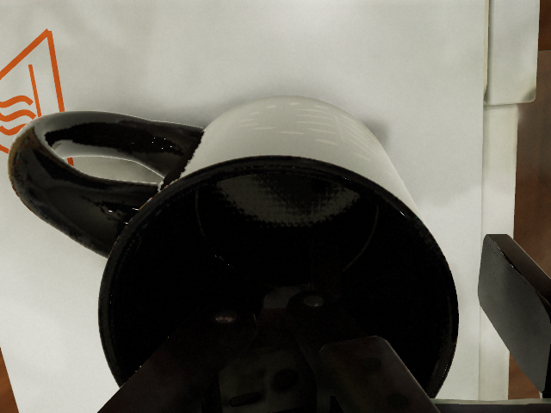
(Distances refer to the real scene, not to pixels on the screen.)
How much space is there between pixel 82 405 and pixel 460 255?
176 millimetres

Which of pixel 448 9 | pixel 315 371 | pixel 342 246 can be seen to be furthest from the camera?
pixel 342 246

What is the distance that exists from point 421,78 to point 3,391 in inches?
18.22

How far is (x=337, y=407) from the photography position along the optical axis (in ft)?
0.323

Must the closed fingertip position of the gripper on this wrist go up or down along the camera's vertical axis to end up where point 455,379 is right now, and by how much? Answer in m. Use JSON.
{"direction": "down", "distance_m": 0.057}

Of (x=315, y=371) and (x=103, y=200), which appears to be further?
(x=103, y=200)

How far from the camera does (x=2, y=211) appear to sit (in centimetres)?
23.2

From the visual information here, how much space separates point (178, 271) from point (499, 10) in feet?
0.459

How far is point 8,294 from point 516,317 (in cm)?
19.9

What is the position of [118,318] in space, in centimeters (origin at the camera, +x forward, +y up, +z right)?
(13.9, -2.7, -3.7)

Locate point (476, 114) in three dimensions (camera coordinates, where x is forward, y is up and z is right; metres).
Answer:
(0.211, 0.033, 0.072)

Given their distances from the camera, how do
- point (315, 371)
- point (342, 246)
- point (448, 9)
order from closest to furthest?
1. point (315, 371)
2. point (448, 9)
3. point (342, 246)

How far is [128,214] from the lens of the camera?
139mm

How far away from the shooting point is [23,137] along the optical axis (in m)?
0.150

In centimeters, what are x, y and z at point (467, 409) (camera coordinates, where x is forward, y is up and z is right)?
(9.5, -3.3, 3.1)

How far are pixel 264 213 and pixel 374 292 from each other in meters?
0.052

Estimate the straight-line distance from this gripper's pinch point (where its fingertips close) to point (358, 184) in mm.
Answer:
57

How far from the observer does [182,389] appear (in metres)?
0.097

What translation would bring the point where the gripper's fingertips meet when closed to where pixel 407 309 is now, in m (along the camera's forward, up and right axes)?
(-0.005, -0.012, -0.001)

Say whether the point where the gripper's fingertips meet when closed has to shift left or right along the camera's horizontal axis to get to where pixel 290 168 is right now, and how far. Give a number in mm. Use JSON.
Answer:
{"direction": "left", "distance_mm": 35}

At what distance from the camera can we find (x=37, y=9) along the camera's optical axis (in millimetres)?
206

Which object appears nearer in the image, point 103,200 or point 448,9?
point 103,200

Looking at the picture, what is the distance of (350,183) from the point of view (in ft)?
0.398

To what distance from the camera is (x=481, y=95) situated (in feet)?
0.683

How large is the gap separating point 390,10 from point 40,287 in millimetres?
175

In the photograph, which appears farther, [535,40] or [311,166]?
[535,40]

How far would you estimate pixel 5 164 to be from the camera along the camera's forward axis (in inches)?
8.87
